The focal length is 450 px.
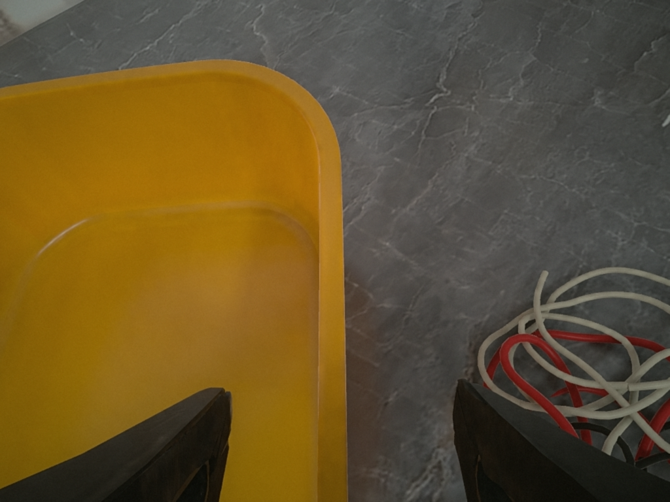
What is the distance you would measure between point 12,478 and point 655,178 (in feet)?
0.874

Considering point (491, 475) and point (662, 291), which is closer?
point (491, 475)

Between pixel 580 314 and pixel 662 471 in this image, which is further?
pixel 580 314

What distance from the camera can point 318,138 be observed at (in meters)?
0.124

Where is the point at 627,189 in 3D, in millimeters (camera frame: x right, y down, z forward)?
(116, -25, 177)

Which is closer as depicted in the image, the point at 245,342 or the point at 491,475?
the point at 491,475

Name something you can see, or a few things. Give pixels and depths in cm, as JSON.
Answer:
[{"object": "red cable", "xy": [510, 371], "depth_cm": 13.7}]

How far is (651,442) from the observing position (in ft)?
0.404

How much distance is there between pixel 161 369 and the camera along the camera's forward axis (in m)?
0.169

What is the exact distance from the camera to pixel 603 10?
22.4 centimetres

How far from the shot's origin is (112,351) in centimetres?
17.5

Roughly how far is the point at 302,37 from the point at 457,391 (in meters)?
0.224

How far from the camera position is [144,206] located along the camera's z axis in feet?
0.658

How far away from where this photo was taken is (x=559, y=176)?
0.185 metres

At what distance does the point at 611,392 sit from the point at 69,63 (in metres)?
0.320

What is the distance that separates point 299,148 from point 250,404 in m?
0.091

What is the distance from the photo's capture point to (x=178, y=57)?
0.847ft

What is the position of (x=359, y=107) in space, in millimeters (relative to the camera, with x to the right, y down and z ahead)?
(12, -71, 219)
